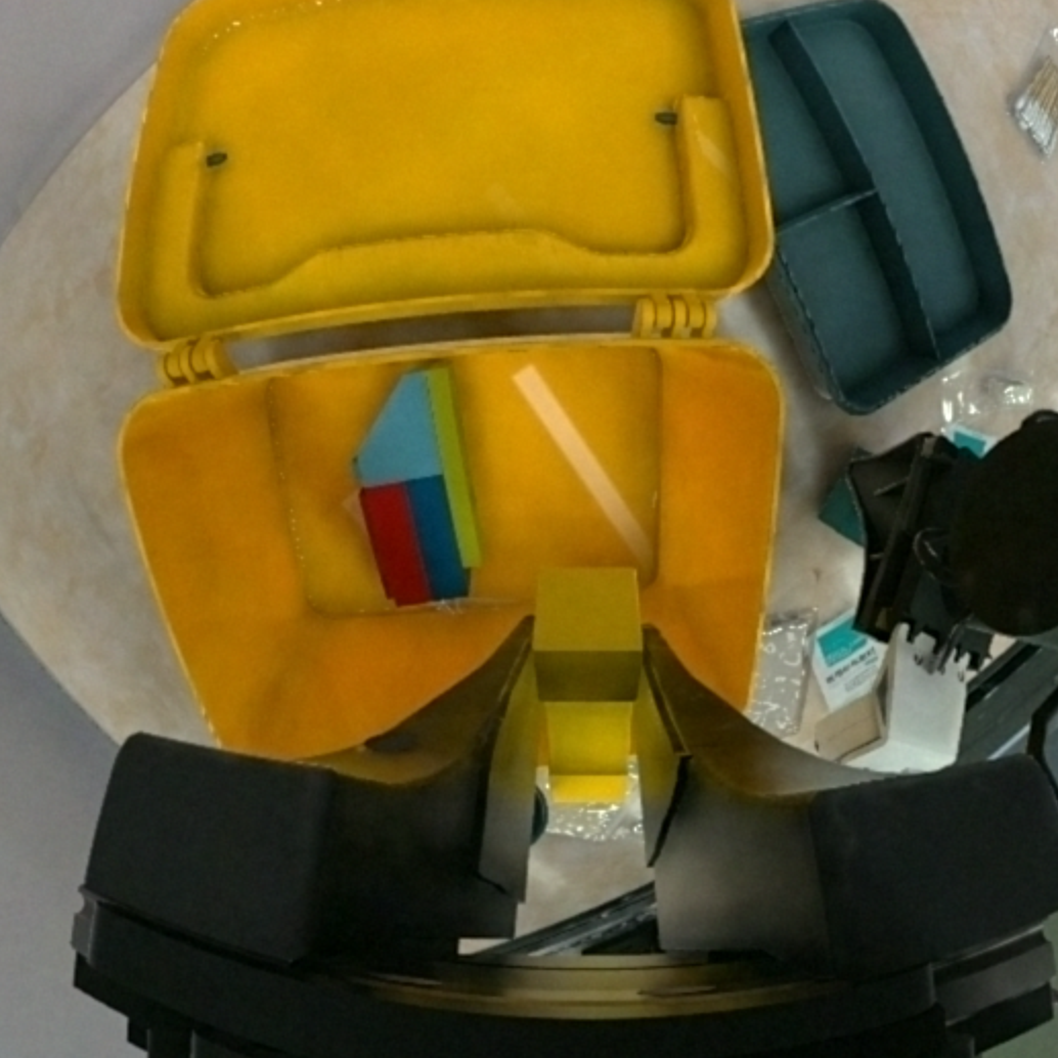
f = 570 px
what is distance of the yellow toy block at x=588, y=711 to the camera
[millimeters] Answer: 145 mm
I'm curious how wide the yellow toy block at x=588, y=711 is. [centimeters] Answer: 2.3 cm
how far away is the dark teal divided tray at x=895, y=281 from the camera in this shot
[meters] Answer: 0.274 m
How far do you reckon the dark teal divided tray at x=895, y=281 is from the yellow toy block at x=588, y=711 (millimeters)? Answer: 286 mm
